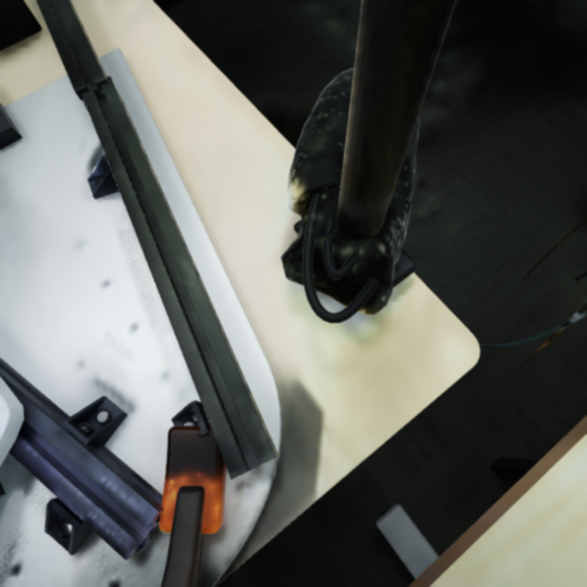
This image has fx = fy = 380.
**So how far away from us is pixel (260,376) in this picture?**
24.1 cm

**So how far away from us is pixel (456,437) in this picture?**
101.3 cm

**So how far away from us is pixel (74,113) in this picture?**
32.4 cm

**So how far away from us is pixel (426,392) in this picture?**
24.5 cm

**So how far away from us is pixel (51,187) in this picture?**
29.7 cm

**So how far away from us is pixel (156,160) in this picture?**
30.3 cm

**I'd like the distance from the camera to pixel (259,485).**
21.9 cm

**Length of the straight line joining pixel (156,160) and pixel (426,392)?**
26.1 cm

